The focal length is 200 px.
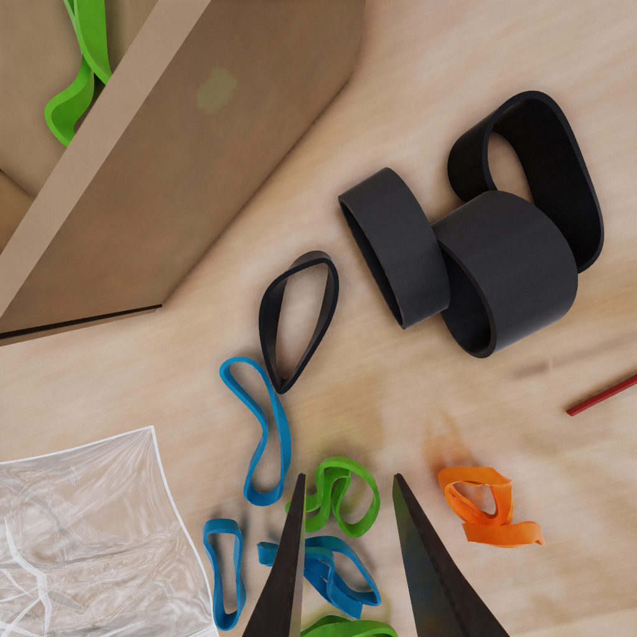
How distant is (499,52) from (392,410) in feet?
0.42

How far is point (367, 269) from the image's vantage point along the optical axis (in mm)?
75

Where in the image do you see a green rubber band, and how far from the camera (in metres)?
[314, 525], 0.094 metres

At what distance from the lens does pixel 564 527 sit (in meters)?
0.10

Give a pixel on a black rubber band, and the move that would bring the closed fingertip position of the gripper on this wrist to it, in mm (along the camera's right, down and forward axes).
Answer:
(374, 204), offset (3, -103, -27)

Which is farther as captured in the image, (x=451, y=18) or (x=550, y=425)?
(x=550, y=425)

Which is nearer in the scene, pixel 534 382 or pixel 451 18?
pixel 451 18

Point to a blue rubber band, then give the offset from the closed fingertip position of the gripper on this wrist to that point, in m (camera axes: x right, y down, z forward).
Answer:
(256, 410), offset (-0.039, -0.031, -0.001)

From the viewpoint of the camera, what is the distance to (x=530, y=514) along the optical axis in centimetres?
10.1

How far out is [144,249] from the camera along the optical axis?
0.05 metres

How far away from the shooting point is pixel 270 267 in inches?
2.95

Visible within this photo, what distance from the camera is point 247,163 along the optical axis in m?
0.06

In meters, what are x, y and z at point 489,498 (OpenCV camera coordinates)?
(0.086, 0.090, 0.099)

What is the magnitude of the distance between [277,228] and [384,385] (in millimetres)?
77

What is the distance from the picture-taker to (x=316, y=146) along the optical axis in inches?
2.61

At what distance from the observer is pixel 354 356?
8.3 centimetres

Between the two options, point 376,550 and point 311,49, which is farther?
point 376,550

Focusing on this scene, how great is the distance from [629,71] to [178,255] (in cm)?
15.4

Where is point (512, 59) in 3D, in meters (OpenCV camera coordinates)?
(0.061, -0.081, 0.061)

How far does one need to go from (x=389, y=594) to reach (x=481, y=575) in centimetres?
5.3
